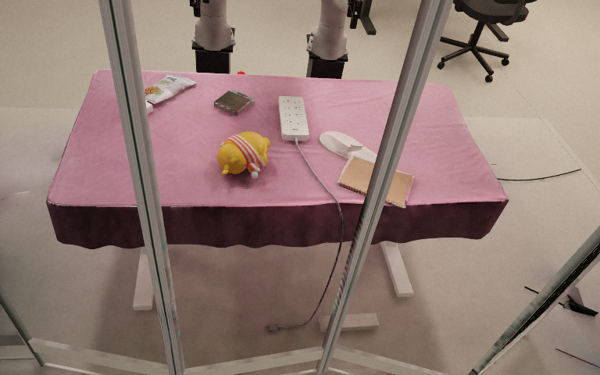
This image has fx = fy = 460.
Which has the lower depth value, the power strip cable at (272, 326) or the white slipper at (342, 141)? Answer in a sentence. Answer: Between the power strip cable at (272, 326) and the white slipper at (342, 141), the one closer to the camera is the white slipper.
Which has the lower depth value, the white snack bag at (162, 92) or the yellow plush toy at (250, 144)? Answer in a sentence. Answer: Between the white snack bag at (162, 92) and the yellow plush toy at (250, 144), the one closer to the camera is the yellow plush toy.
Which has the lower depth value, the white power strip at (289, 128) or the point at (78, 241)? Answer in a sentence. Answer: Between the white power strip at (289, 128) and the point at (78, 241), the one closer to the camera is the point at (78, 241).
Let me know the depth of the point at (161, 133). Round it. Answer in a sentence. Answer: The distance from the camera to the point at (161, 133) is 1.5 m.
